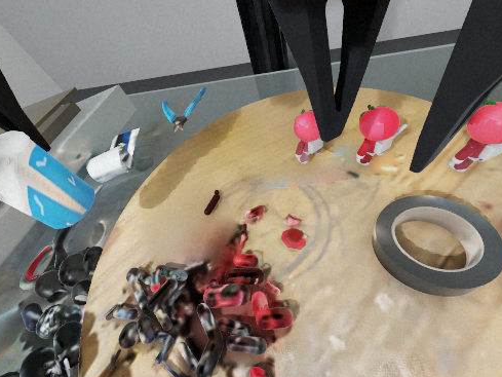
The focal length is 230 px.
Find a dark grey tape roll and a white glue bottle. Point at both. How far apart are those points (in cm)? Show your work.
Dark grey tape roll: pixel (486, 262), depth ≈ 12.2 cm
White glue bottle: pixel (27, 172), depth ≈ 15.3 cm
Difference in the image plane ≈ 28.1 cm
Depth difference = 15.3 - 12.2 = 3.1 cm
Straight-line distance = sqrt(difference in the image plane^2 + depth difference^2) = sqrt(28.1^2 + 3.1^2) = 28.3 cm
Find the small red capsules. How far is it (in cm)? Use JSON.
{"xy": [264, 314], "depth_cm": 14.5}
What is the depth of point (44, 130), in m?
0.350
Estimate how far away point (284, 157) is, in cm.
23.8
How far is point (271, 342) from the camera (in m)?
0.144
